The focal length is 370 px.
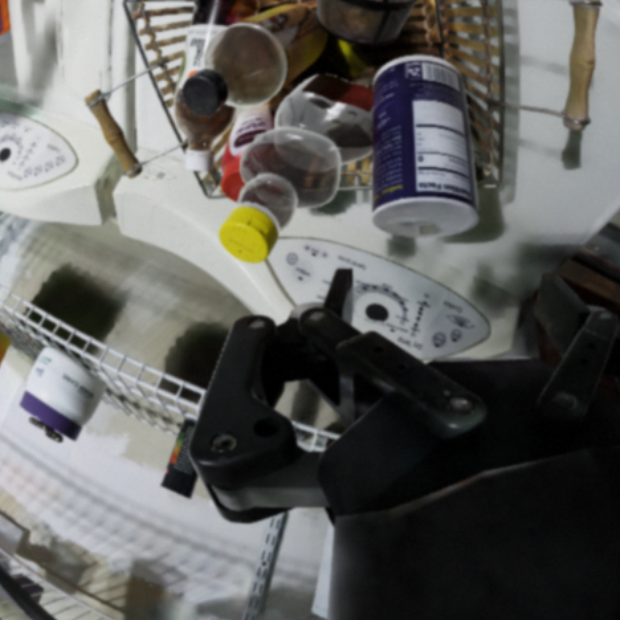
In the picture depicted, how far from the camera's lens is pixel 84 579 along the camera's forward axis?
46.7cm

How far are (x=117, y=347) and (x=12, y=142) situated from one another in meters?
0.456

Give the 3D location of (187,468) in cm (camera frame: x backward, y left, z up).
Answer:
(-38.5, 14.4, -18.0)

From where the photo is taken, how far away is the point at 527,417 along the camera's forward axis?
0.072m

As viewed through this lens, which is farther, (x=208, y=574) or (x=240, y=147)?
(x=208, y=574)

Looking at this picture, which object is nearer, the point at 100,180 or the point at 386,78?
the point at 386,78

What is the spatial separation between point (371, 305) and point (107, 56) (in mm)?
518

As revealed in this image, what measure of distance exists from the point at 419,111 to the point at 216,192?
34.6 centimetres

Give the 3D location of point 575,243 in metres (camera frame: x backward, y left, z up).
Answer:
(-0.409, -0.362, 0.087)

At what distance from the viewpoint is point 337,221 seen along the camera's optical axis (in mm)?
516

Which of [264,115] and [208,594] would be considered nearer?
[264,115]

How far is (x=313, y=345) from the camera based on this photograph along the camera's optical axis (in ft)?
0.379

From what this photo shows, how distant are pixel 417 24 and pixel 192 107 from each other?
23.1 cm

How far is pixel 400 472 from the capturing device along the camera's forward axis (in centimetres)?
6.7

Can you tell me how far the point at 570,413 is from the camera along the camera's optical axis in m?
0.063

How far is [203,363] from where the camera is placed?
0.739m

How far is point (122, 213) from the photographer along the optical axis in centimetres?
52.9
